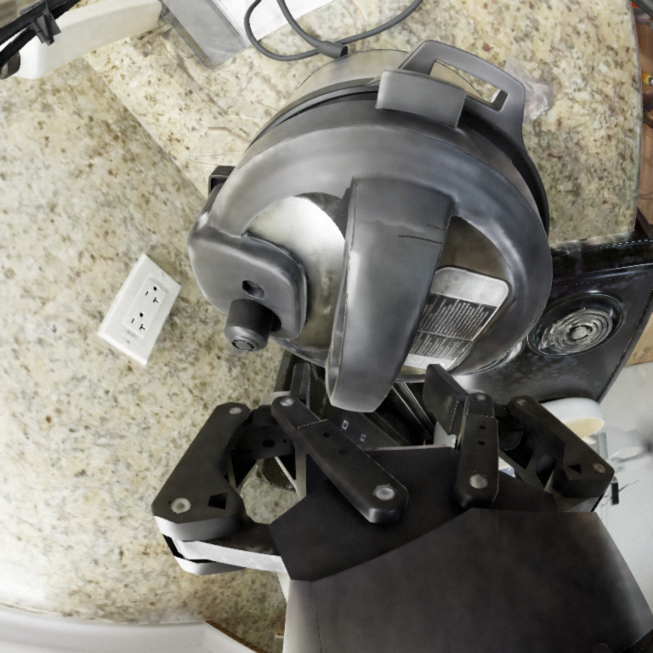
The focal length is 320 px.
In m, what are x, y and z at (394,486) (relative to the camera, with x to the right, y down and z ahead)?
(0.017, 0.039, 0.069)

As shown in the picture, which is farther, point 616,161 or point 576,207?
point 576,207

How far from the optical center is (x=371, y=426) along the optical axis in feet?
1.848

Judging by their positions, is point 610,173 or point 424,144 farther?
point 610,173

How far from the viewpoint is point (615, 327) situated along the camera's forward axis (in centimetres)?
41.0

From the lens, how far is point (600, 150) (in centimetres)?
24.2

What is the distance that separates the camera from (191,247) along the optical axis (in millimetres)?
174

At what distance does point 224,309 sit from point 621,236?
1.764ft

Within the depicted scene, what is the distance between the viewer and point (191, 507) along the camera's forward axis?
0.211 feet

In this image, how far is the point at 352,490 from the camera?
70 mm

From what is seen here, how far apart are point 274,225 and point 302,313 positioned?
5.8cm

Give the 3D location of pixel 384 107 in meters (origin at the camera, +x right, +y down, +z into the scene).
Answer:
(0.026, -0.097, 0.117)

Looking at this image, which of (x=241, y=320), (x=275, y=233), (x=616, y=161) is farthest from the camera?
(x=616, y=161)

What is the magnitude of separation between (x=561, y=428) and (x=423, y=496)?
6.6 cm

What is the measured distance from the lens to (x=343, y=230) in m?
0.143

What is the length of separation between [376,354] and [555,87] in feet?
1.154

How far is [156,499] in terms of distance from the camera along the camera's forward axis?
64 millimetres
